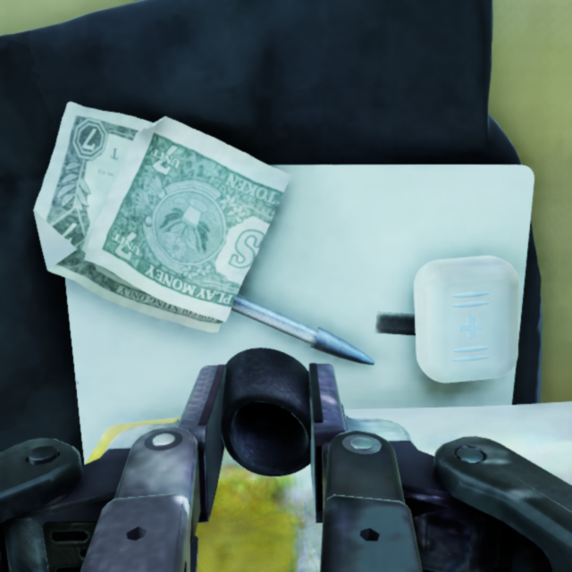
Operator check: the small white case seen at column 464, row 325 left or right of TCP?
right
What lateral correction lines the TCP up with the pen seen at column 252, row 310, in cm? Round it. Just the number. Positive means right.
-1
In gripper-forward terms, how far away is the pen seen at column 252, row 310 from the tips, in cm? Round it. Just the number.
8
